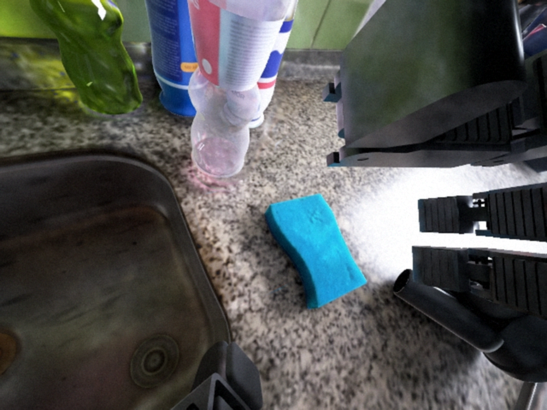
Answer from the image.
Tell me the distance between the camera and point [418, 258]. 5.1 inches
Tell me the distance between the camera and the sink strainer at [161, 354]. 10.4 inches
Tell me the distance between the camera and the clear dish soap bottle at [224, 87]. 6.3 inches
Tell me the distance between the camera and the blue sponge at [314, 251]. 8.6 inches
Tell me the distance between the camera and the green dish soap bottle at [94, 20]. 6.9 inches
